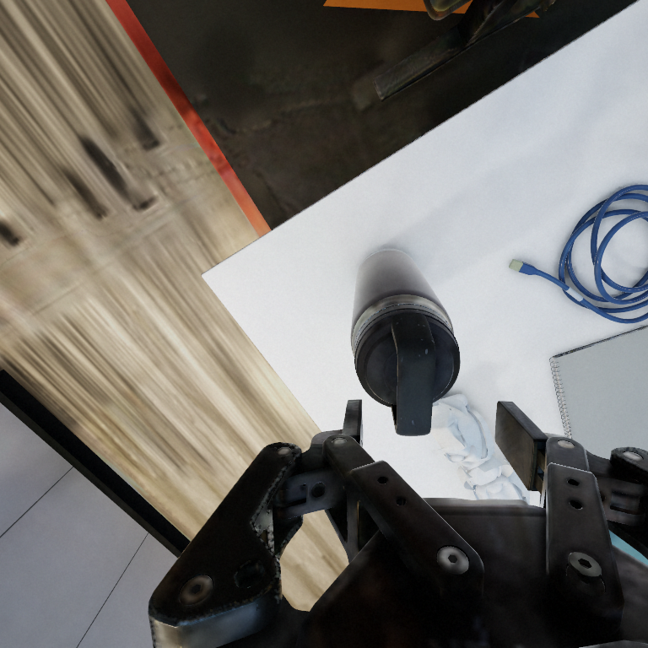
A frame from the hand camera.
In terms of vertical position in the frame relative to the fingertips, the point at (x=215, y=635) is further down.
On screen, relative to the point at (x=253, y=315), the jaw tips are lower.
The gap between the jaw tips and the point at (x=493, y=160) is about 352 mm.
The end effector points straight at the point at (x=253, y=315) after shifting 191 mm to the left and 0 mm up.
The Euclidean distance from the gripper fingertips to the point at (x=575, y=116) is 409 mm.
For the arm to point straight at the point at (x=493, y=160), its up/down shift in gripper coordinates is 194 mm up.
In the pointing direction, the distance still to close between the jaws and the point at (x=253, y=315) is 309 mm.
